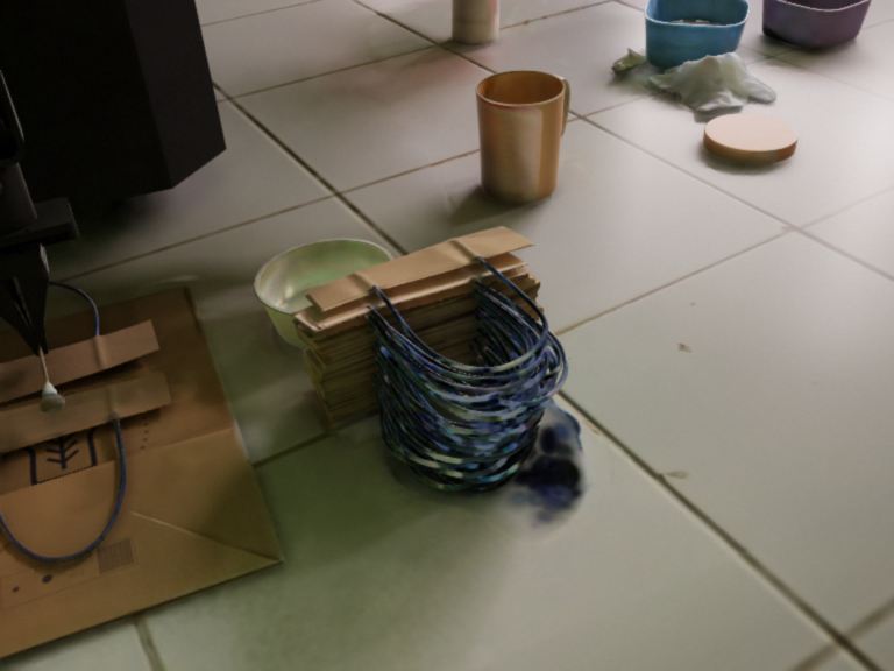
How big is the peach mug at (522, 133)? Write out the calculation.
Real size ~ 12.8 cm
Edges: (522, 69), (522, 202)
Size in the image = 202 - 69 = 133 px
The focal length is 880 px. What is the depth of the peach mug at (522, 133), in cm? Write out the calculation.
Depth = focal length * real size / size in the image = 880 * 12.8 / 133 = 84.7 cm
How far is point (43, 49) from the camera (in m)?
0.711
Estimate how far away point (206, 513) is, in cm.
54.3
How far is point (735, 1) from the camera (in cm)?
112.6
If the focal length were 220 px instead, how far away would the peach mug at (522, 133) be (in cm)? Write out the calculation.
Depth = focal length * real size / size in the image = 220 * 12.8 / 133 = 21.2 cm
